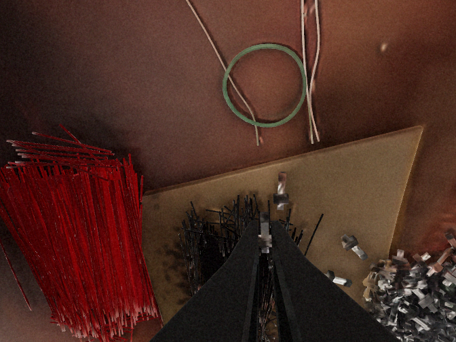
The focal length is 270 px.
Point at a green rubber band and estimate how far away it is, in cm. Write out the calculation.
Pixel: (296, 57)
Opposite edges: (246, 122), (284, 46)
Size in pixels = √((284 − 246)² + (122 − 46)²) = 85 px
Actual size ≈ 3.3 cm
Depth = focal length × actual size ÷ size in pixels = 270 × 3.3 ÷ 85 = 10.5 cm
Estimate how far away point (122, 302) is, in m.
0.15
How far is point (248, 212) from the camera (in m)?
0.12
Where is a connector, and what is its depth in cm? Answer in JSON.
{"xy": [264, 244], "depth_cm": 10.9}
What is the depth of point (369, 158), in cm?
12.0
